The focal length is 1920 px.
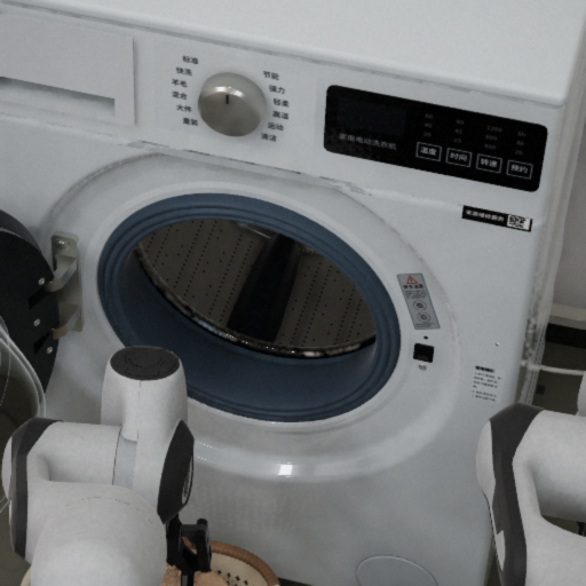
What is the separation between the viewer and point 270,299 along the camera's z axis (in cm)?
238.3

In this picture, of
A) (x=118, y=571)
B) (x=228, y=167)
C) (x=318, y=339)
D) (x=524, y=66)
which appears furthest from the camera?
(x=318, y=339)

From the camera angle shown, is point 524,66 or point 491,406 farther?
point 491,406

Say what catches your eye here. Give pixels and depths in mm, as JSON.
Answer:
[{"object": "washer knob", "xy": [226, 96], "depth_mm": 1807}, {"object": "washing machine drawer", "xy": [104, 63], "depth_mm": 1847}]

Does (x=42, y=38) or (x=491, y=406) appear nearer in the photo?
(x=42, y=38)

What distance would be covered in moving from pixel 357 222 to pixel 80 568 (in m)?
0.549

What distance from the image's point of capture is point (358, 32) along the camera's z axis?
5.876 ft

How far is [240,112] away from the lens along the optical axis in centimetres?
181.7

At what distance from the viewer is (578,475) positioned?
172.8 centimetres

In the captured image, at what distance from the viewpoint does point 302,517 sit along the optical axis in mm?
2250

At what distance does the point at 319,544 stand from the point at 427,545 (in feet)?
0.443

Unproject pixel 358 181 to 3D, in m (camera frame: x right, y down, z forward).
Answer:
(0.064, -0.108, 1.867)

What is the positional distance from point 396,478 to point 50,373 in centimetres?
40.3

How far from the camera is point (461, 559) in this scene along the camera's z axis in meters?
2.225

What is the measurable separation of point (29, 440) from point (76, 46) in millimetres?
381

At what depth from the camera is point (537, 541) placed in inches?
62.90

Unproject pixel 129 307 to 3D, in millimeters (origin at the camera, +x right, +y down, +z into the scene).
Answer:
(-180, 16, 2120)

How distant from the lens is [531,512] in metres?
1.642
